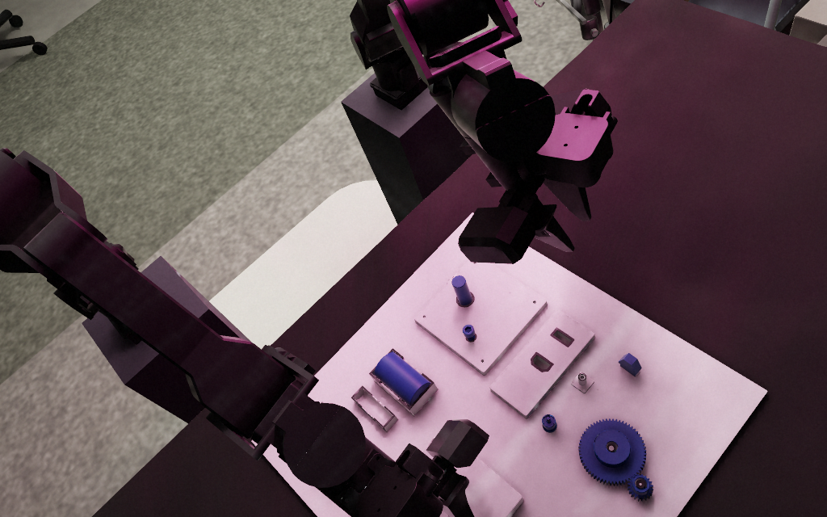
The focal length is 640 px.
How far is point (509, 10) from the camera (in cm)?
47.2
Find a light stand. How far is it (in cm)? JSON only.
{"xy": [588, 24], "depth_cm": 95.5}
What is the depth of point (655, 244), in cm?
73.9
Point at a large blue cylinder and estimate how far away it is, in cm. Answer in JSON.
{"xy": [403, 383], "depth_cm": 68.1}
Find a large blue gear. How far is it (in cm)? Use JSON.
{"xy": [630, 444], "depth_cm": 61.3}
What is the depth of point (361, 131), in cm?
104.1
